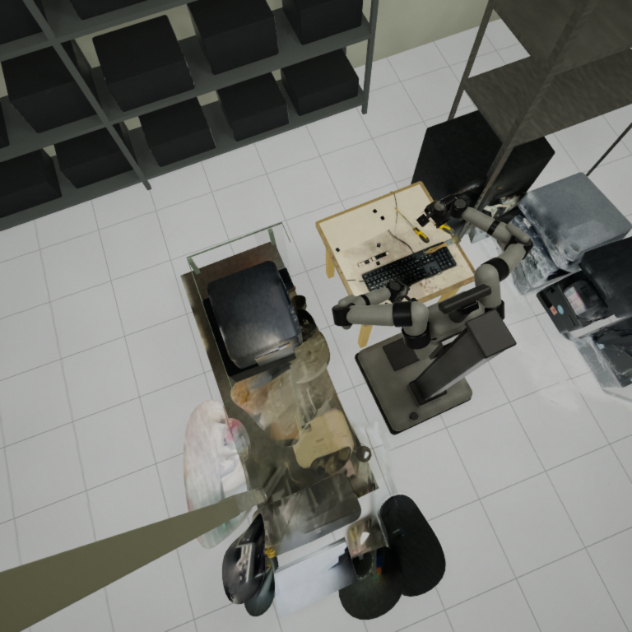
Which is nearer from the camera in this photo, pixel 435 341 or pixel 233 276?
pixel 435 341

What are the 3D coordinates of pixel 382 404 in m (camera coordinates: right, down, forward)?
(0.350, 0.468, 2.344)

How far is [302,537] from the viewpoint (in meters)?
2.083

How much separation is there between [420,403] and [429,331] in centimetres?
78.0

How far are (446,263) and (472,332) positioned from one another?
80.8 cm

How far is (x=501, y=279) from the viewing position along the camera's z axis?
1559 mm

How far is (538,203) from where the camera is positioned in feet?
7.535

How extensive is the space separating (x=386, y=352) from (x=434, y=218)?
0.778m

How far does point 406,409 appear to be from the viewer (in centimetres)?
230.9

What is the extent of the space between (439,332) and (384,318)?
208 mm

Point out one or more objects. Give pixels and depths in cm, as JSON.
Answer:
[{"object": "black keyboard", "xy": [432, 267], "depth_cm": 209.6}]

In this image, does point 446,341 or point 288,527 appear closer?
point 446,341

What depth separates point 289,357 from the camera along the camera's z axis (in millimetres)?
2177

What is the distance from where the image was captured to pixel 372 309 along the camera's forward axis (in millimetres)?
1535

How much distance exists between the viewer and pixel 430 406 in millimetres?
2309

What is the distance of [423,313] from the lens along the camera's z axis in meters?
1.470

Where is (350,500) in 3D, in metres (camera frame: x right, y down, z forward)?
(0.163, 0.884, 2.122)
